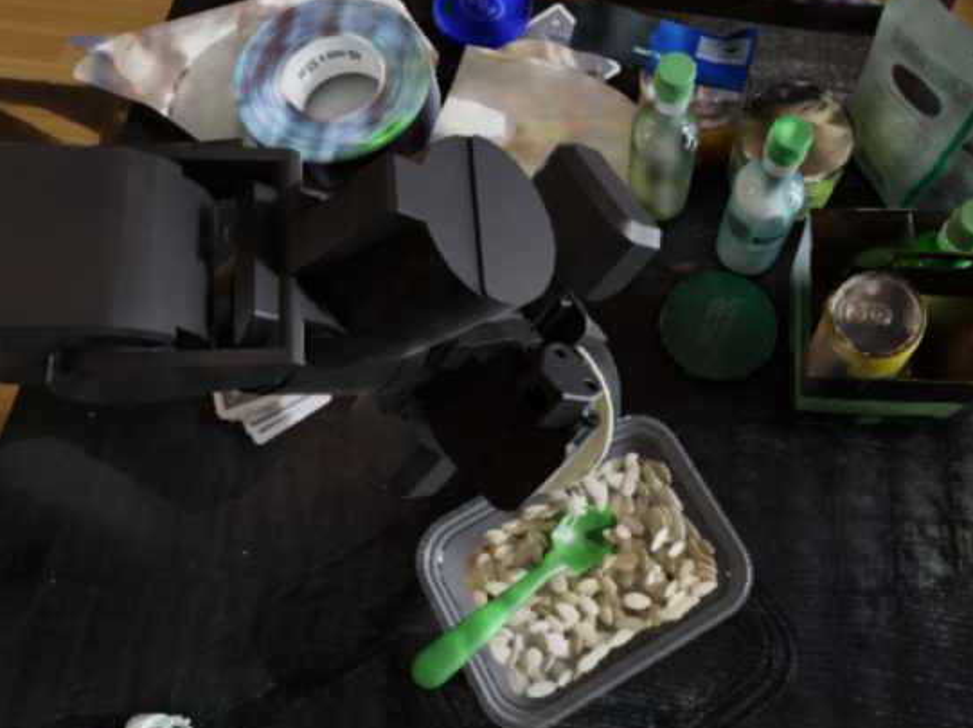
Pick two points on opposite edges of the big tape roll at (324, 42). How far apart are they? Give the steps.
Physical span ≈ 15.3 cm
Edges: (246, 129), (427, 47)
Span in the image = √((427 − 246)² + (129 − 47)²) = 199 px
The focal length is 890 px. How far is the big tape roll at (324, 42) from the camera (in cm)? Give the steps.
Distance = focal length × physical span / span in the image = 890 × 15.3 / 199 = 68.4 cm
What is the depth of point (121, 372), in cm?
26.0
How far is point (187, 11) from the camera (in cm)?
76.9
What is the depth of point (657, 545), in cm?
56.3
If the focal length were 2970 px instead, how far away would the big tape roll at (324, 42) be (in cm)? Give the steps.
Distance = focal length × physical span / span in the image = 2970 × 15.3 / 199 = 228.3 cm
